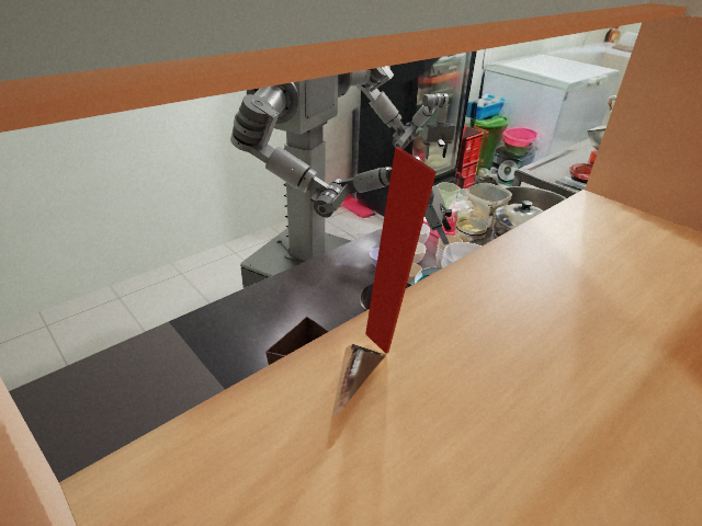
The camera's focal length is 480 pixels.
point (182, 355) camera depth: 4.7 feet.
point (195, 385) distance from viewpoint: 4.4 feet.
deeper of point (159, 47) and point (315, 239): Point (315, 239).
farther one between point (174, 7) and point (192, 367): Point (192, 367).
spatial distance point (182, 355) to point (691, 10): 6.7 feet.
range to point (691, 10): 5.3 feet.
